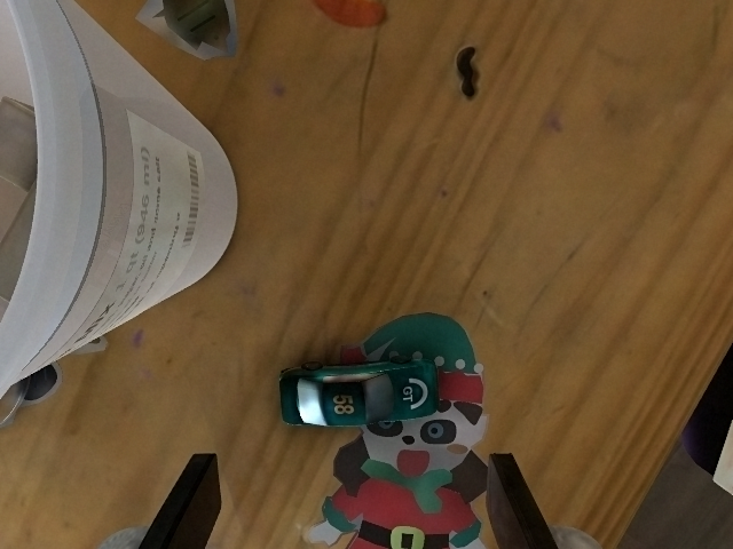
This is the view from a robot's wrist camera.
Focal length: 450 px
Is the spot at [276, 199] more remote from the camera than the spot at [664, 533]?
no
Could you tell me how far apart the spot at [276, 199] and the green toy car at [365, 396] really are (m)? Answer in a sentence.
The distance is about 0.09 meters.
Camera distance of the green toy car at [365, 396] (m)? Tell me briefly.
Roughly 0.19 meters from the viewpoint.
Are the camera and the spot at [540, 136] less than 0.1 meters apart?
no
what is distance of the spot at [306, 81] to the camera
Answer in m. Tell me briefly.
Somewhere near 0.19 meters.
